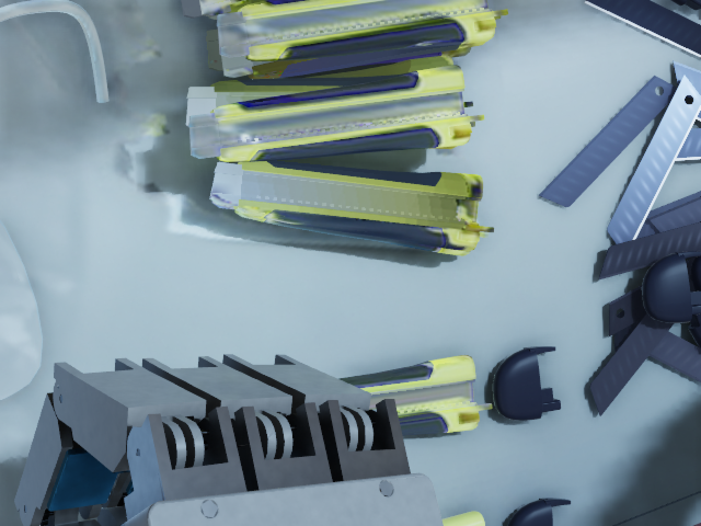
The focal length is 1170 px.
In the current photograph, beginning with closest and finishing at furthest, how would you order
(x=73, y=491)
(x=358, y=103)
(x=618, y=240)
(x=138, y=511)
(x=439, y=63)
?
(x=138, y=511) → (x=73, y=491) → (x=358, y=103) → (x=439, y=63) → (x=618, y=240)

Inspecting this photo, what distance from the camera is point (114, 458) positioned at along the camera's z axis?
1.173ft

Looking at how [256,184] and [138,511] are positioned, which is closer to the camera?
[138,511]

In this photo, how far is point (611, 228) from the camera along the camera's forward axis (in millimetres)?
634

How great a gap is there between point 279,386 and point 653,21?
35.3 centimetres

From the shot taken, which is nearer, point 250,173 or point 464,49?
point 250,173

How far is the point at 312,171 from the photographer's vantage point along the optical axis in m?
0.551

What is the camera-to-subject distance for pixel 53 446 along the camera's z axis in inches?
15.73

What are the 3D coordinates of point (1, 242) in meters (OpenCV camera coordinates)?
(-0.158, -0.009, 0.528)

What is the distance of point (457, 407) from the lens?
1.950 feet

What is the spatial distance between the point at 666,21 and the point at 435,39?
0.163 m

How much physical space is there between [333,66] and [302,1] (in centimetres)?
3.7

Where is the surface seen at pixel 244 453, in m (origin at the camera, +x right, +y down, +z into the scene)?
(-0.032, 0.058, 0.354)

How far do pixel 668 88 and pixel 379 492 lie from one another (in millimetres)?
365

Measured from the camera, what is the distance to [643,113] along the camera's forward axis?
2.096 ft

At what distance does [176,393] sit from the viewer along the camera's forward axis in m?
0.369

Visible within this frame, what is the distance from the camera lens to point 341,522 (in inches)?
13.95
